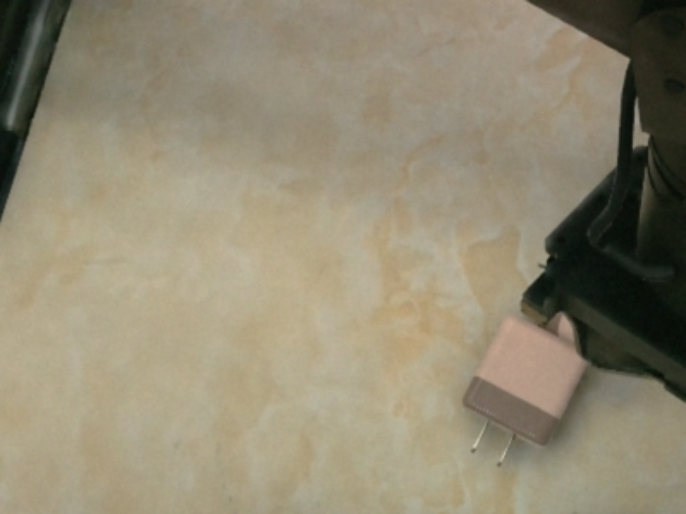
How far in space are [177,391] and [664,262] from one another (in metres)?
0.292

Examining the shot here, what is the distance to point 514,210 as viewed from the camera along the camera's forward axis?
20.66 inches

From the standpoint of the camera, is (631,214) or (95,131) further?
(95,131)

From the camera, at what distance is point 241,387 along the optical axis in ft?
1.708

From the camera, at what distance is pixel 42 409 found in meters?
0.528

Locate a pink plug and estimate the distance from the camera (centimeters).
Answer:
(520, 367), 48.2 centimeters

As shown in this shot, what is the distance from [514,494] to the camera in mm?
497

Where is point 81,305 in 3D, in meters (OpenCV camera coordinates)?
(-0.128, 0.023, 0.538)

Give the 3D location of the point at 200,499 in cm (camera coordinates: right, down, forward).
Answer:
(-6.6, 11.2, 51.1)

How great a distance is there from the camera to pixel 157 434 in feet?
1.706

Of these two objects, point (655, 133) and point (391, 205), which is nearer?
point (655, 133)

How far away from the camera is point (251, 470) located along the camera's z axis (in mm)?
512

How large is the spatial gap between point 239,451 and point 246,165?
13.9 cm

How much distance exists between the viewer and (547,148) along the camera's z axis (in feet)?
1.737

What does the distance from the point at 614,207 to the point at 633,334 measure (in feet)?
0.141

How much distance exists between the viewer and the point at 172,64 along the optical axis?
1.836ft

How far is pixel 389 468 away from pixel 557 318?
0.103 metres

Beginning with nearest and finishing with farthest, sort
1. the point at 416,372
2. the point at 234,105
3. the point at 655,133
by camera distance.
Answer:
the point at 655,133, the point at 416,372, the point at 234,105
